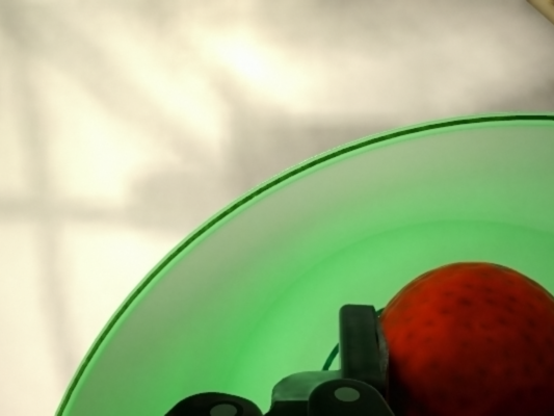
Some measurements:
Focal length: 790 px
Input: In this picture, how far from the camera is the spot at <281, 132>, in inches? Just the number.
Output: 7.7
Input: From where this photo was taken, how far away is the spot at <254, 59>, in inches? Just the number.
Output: 7.7
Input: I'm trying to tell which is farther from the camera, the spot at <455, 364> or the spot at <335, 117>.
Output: spot at <335, 117>
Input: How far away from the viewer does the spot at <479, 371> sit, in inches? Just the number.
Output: 5.2
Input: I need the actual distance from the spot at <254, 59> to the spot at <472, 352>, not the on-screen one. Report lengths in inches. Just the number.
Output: 3.7
